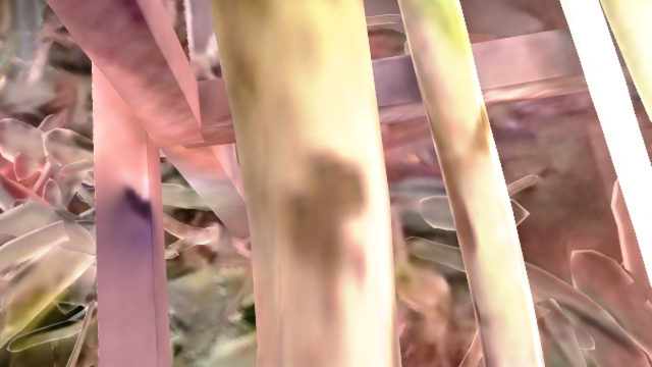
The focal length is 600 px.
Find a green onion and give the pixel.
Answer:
(482, 227)

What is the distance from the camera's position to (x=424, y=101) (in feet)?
0.727

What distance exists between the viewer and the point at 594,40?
212 millimetres

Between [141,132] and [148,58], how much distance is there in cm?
6.4

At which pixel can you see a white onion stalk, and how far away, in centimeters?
(602, 89), 20.9 centimeters

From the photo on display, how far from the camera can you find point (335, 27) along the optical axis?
0.085 meters

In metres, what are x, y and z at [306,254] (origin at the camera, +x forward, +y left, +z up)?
(0.076, 0.003, -0.009)

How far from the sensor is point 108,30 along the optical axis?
156 mm

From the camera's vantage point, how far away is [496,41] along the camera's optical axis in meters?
0.240

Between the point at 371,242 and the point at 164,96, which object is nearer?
the point at 371,242

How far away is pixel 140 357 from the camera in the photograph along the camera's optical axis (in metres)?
0.210

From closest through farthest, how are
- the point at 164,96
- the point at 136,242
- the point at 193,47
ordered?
1. the point at 164,96
2. the point at 136,242
3. the point at 193,47

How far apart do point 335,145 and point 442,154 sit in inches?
5.44

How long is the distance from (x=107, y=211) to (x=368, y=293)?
168 mm

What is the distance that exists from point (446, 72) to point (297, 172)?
0.484ft

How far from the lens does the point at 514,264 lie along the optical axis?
0.200 m

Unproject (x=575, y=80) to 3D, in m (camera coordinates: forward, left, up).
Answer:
(0.240, -0.100, 0.042)

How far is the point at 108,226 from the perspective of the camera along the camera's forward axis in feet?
0.728

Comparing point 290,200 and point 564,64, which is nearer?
point 290,200
